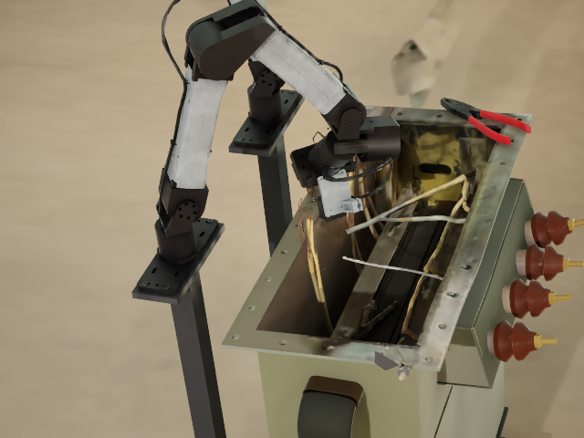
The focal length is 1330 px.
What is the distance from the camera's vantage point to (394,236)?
8.238 feet

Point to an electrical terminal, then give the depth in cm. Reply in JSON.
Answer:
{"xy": [549, 260], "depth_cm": 230.7}

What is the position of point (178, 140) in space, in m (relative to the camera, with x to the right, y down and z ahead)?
(-0.177, -0.122, 2.085)

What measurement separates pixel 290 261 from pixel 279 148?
390 mm

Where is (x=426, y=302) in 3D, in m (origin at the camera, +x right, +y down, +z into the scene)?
(0.236, 0.146, 2.340)

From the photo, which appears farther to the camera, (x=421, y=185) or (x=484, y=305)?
(x=421, y=185)

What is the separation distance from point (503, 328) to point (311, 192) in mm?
437

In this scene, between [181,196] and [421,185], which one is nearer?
[181,196]

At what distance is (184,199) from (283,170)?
516mm

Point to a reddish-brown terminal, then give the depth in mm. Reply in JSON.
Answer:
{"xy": [523, 341], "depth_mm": 2129}

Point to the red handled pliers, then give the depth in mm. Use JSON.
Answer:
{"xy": [460, 109], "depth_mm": 2549}

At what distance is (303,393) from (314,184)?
369 mm

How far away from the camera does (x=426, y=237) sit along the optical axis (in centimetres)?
248.7

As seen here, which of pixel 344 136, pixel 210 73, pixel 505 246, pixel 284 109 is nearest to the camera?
pixel 210 73

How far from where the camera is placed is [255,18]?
1989 millimetres

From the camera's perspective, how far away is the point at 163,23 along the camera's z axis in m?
2.032

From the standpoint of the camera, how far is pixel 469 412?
250.9 cm

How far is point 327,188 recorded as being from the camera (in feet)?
7.368

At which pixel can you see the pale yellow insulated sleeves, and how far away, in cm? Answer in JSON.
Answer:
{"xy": [318, 291], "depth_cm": 231.3}

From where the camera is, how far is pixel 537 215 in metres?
2.388

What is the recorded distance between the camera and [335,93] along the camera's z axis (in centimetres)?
209.3
